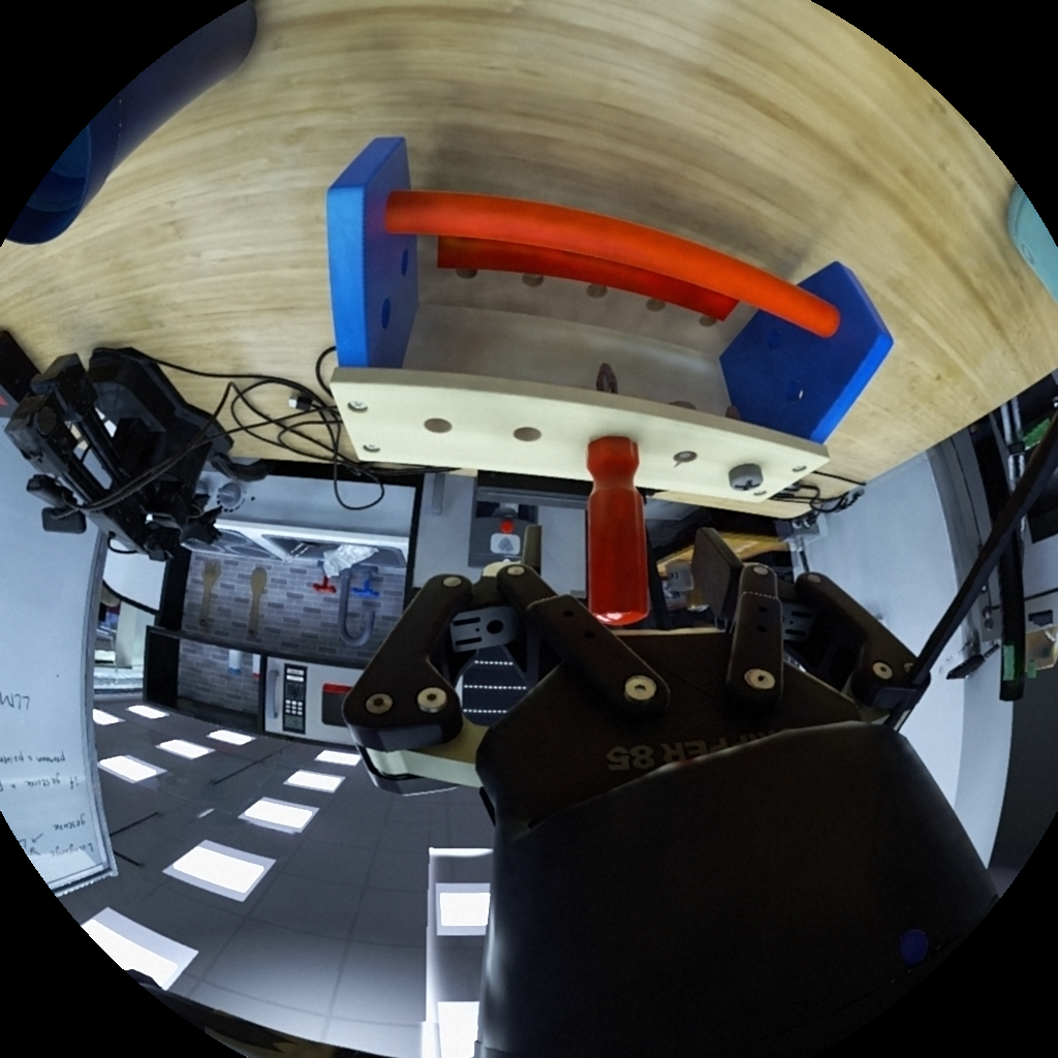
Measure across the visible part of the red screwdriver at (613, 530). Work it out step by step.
Real span ≈ 2.4 cm
Endpoints: (587, 531), (644, 529)
Span in pixels = √((644 - 587)² + (531 - 529)²) = 57 px
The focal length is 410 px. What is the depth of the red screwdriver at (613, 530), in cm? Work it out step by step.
Depth = focal length · real span / span in pixels = 410 · 2.4 / 57 = 17.3 cm
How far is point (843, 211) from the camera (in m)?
0.136
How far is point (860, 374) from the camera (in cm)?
14.5
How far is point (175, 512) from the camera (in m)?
0.326
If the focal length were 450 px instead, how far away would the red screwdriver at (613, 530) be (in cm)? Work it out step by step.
Depth = focal length · real span / span in pixels = 450 · 2.4 / 57 = 18.9 cm
